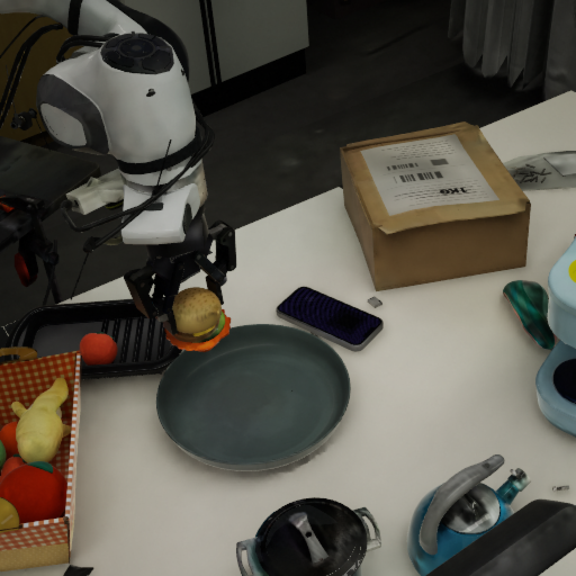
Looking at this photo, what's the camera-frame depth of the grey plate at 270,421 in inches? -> 45.1in
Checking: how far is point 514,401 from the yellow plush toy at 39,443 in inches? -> 23.3in
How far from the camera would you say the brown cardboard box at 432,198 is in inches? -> 51.2in
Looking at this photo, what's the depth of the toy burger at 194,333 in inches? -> 41.8in
